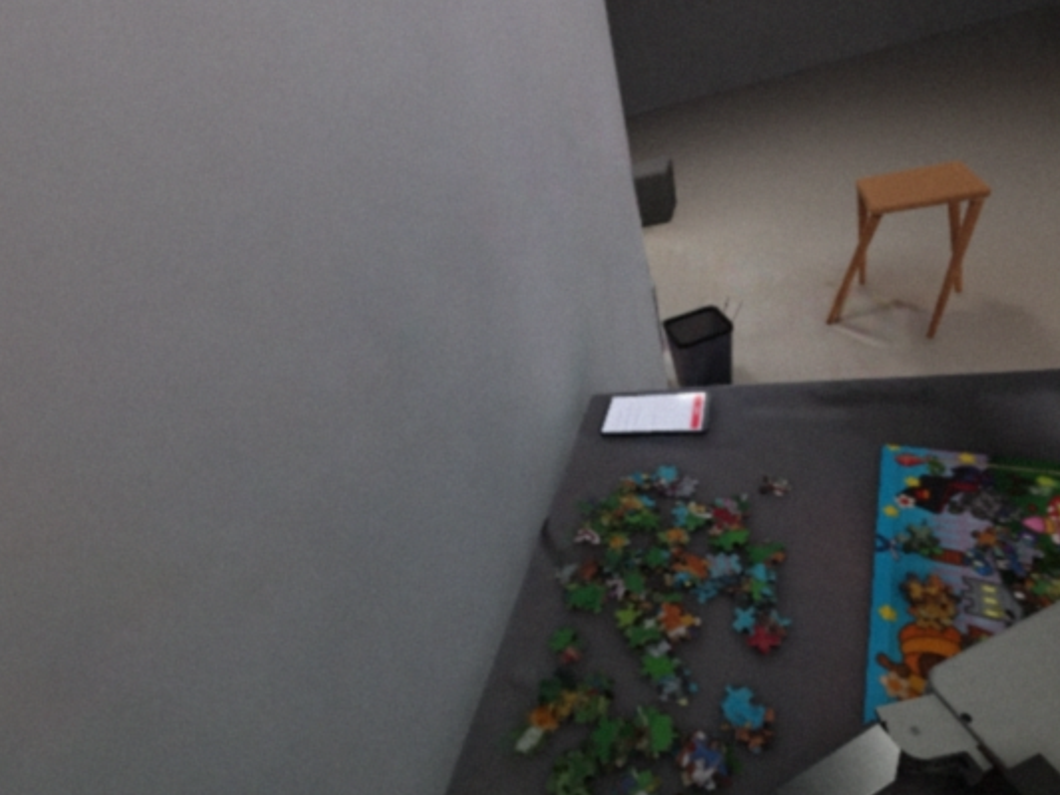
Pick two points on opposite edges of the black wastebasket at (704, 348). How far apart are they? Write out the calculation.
Physical size ≈ 23.0 cm
Edges: (671, 357), (733, 341)
Apparent size = √((733 − 671)² + (357 − 341)²) = 64 px
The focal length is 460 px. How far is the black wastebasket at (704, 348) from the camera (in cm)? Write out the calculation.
Distance from the camera = focal length × physical size / apparent size = 460 × 23.0 / 64 = 165.3 cm
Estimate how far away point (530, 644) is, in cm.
44.2
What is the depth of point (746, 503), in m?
0.496
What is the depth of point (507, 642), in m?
0.450
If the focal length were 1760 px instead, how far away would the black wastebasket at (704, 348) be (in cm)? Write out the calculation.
Distance from the camera = focal length × physical size / apparent size = 1760 × 23.0 / 64 = 632.5 cm
